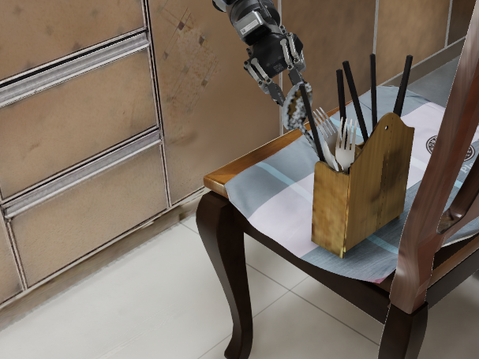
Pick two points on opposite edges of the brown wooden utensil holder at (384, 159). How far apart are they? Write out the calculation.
Real size ≈ 17.7 cm
Opposite edges: (311, 222), (411, 152)
Size in the image = √((411 − 311)² + (222 − 152)²) = 122 px
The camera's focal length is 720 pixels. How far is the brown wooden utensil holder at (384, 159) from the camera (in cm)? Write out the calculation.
Depth = focal length × real size / size in the image = 720 × 17.7 / 122 = 104.5 cm
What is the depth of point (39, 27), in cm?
133.4
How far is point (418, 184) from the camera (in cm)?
118.7
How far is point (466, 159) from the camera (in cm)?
123.5
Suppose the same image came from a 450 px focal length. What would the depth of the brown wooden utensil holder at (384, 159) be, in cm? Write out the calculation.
Depth = focal length × real size / size in the image = 450 × 17.7 / 122 = 65.3 cm
